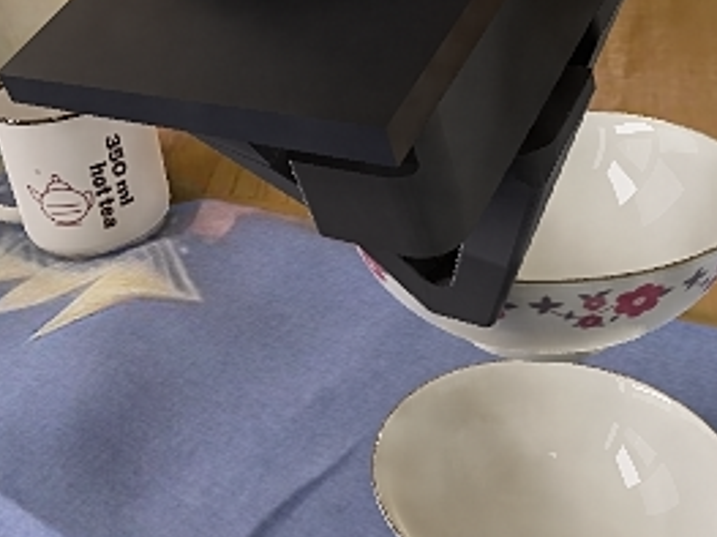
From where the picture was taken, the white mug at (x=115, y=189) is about 445 mm away.
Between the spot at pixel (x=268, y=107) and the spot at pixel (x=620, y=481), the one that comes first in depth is the spot at pixel (x=268, y=107).
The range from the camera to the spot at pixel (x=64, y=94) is 124 mm.
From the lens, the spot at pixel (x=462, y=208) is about 120 mm away.
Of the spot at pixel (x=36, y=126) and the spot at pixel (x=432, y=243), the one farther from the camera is the spot at pixel (x=36, y=126).
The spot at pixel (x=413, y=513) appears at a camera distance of 289 mm.
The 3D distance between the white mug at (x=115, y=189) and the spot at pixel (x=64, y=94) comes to 331 mm.
